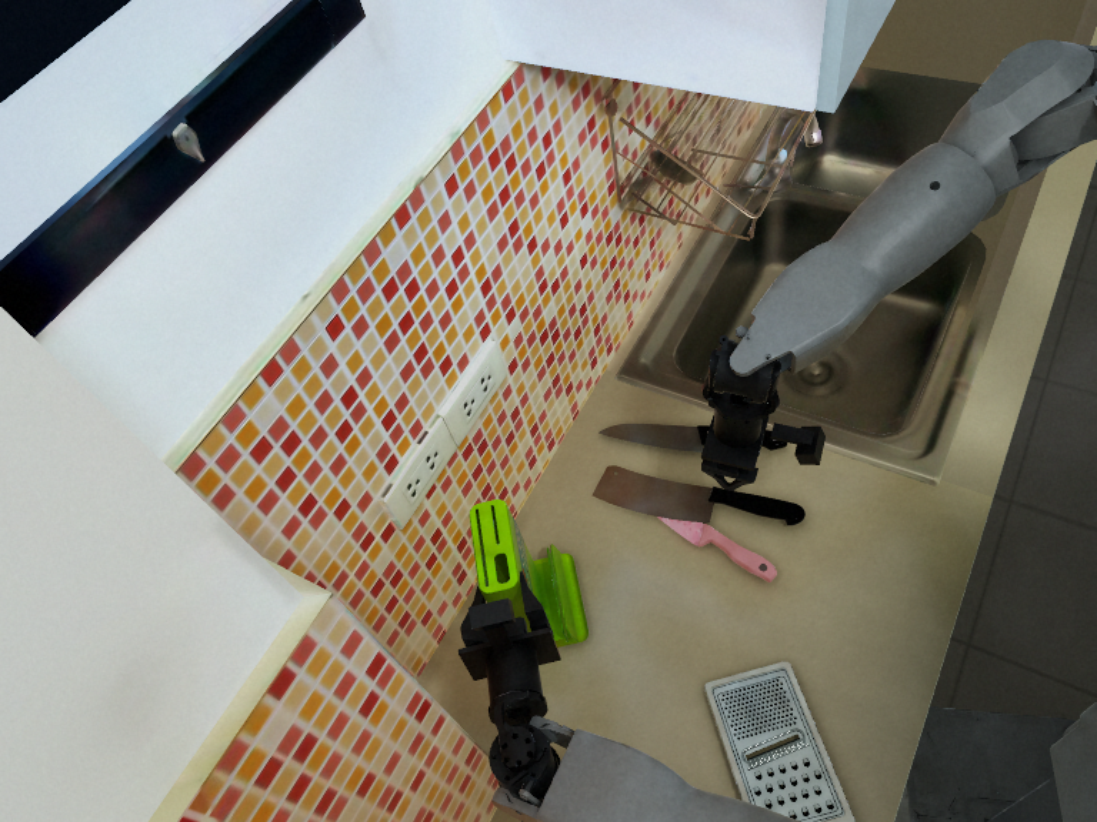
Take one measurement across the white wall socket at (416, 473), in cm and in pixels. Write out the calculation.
Actual size ≈ 12.4 cm
Endpoints: (388, 515), (448, 427)
Size in pixels = √((448 − 388)² + (515 − 427)²) = 107 px
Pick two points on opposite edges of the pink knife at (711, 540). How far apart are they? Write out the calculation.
Actual size ≈ 16.3 cm
Endpoints: (671, 519), (776, 573)
Size in pixels = √((776 − 671)² + (573 − 519)²) = 118 px
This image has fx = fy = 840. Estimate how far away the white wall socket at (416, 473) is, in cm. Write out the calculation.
Depth = focal length × actual size ÷ size in pixels = 840 × 12.4 ÷ 107 = 97.3 cm
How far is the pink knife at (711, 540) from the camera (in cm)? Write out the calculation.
Depth = focal length × actual size ÷ size in pixels = 840 × 16.3 ÷ 118 = 116.0 cm
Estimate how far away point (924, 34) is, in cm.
174.2
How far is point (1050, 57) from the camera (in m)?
0.86
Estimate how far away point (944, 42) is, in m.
1.72
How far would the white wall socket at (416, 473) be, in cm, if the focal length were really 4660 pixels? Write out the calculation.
Depth = focal length × actual size ÷ size in pixels = 4660 × 12.4 ÷ 107 = 540.0 cm
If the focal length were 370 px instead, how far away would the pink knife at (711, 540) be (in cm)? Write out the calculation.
Depth = focal length × actual size ÷ size in pixels = 370 × 16.3 ÷ 118 = 51.1 cm
